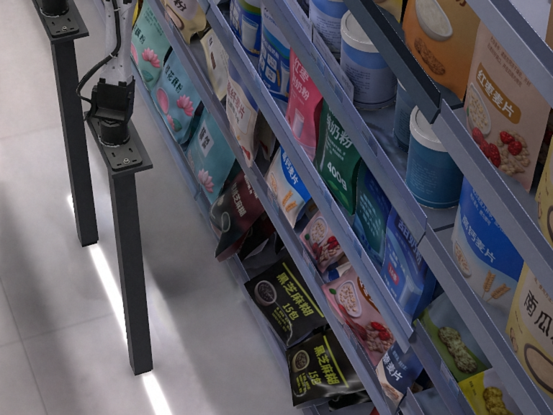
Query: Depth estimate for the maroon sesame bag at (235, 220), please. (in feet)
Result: 12.3
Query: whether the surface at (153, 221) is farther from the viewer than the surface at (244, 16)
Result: yes
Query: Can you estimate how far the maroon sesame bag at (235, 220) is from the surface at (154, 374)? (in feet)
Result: 1.5
